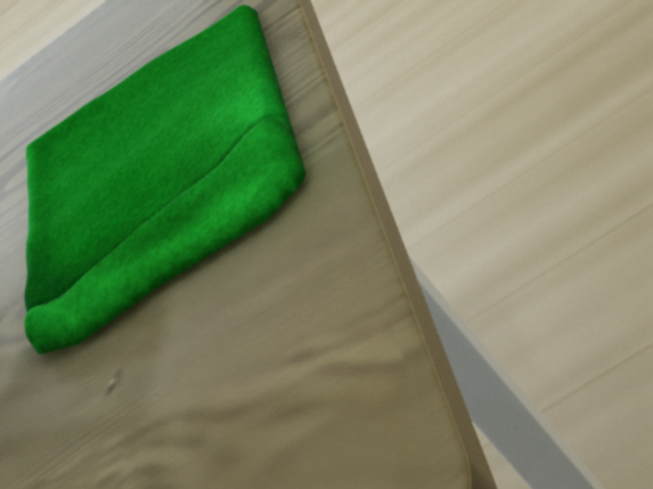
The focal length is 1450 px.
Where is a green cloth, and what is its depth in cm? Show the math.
Position in the image: (163, 132)
Endpoints: (26, 260), (281, 92)
Span in the image = √((281 − 26)² + (260 − 92)²) = 305 px
Real span ≈ 16.2 cm
Distance = focal length × real span / span in the image = 1450 × 16.2 / 305 = 77.0 cm
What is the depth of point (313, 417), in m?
0.562
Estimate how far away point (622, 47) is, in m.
1.875
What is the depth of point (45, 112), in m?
0.926
